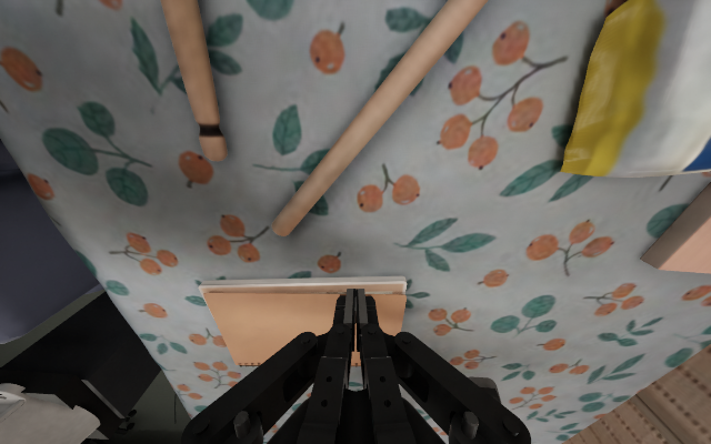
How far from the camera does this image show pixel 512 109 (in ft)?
0.462

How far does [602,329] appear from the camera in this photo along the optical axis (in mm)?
248

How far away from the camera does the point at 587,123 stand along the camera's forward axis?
0.134m

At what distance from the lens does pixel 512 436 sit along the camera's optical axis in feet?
0.243

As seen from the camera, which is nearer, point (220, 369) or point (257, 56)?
point (257, 56)

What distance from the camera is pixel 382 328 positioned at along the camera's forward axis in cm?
23.5

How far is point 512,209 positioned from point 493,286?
0.294ft

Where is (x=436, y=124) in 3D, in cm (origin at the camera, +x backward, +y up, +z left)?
(-14.6, 6.7, -5.6)

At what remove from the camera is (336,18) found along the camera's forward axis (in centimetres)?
12.0

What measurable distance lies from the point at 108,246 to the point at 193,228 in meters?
0.093

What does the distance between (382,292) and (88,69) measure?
0.270m

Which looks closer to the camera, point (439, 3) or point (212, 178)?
point (439, 3)

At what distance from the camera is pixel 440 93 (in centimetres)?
13.7

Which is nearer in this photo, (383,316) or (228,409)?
(228,409)

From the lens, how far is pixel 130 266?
0.213 m

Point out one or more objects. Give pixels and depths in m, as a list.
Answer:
- wooden dowel [331, 163]: 0.144 m

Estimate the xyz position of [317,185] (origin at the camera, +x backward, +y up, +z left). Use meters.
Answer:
(-0.151, 0.026, 0.027)

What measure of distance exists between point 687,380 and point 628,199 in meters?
0.542
